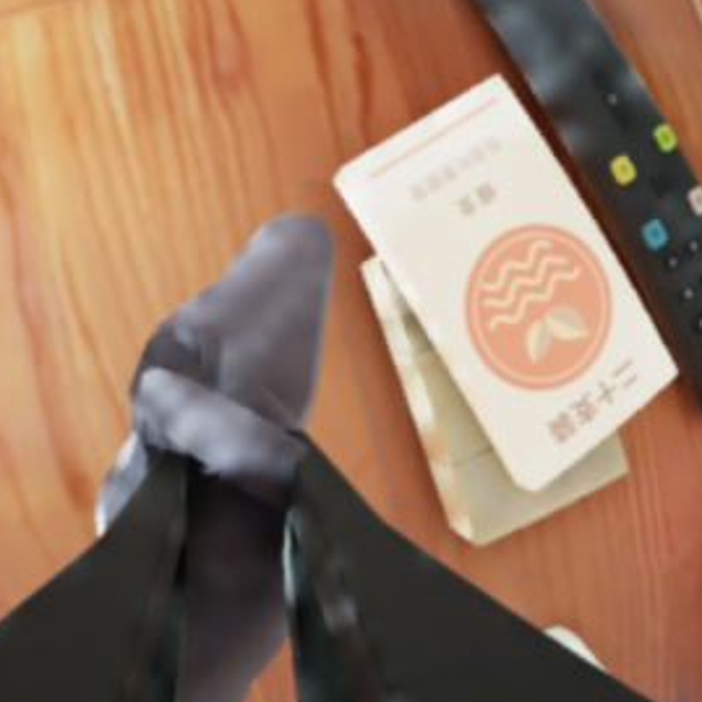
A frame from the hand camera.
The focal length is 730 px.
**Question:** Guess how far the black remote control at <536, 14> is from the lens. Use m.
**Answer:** 0.214

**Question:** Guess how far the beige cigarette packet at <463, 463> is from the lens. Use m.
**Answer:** 0.199

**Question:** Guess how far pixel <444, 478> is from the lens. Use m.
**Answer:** 0.209

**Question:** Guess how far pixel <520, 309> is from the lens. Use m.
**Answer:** 0.189

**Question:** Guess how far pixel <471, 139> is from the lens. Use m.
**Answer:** 0.187

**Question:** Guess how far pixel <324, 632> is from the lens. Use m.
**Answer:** 0.096

